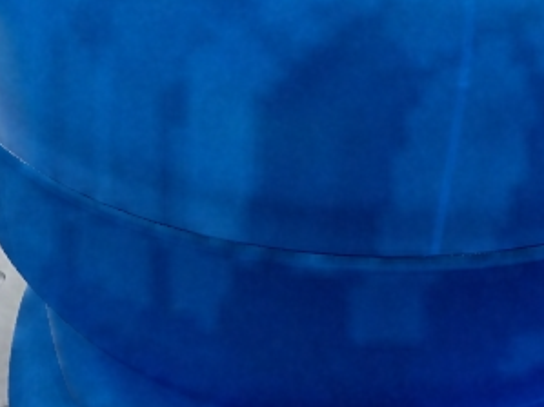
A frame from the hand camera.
Operator: Report the depth value at the spot at pixel (64, 404). Answer in cm.
Robot: 9.9
Operator: From where this photo was taken, how far away is the spot at pixel (177, 318)? Answer in cm.
Robot: 6.5
Operator: In this picture, how far from the camera is the spot at pixel (231, 291)? Answer in cm.
Robot: 6.2
Operator: Determine whether the spot at pixel (60, 142) is positioned at a distance of less than 20 centimetres from the camera. True or false?
Robot: True
Operator: Quick check: how far is the spot at pixel (235, 198) from the spot at pixel (186, 124)? Answer in cm.
Robot: 0.5
Operator: What's the distance from my viewpoint to the spot at pixel (235, 198)? Answer in cm.
Robot: 5.7
